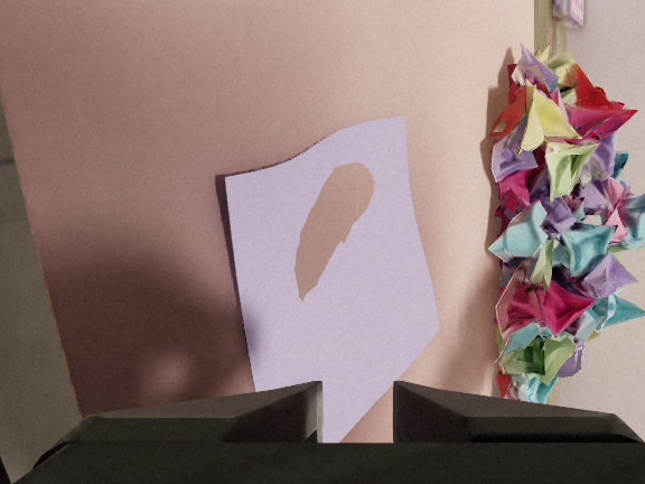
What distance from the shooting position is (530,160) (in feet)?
1.275

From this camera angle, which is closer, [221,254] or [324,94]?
[221,254]

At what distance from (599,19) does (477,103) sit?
0.491m

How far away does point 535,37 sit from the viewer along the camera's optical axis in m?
0.535

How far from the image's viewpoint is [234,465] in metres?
0.046

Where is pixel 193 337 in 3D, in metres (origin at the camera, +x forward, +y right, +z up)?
(0.150, -0.039, -0.029)

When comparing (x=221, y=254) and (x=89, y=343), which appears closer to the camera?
(x=89, y=343)

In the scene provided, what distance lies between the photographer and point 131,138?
130 millimetres

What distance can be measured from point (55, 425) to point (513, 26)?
0.686 metres

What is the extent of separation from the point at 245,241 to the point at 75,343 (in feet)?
0.190

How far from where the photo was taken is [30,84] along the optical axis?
0.360 ft

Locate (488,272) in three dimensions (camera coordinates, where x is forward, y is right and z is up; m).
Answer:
(0.414, 0.147, -0.027)

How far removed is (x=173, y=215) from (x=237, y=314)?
0.137 ft

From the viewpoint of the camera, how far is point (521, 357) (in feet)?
1.452

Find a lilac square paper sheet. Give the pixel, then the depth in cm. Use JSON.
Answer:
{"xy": [340, 342], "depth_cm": 21.6}

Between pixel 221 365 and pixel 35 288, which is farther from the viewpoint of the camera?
pixel 35 288

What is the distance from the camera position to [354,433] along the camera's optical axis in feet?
0.767

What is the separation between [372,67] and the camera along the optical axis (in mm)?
228
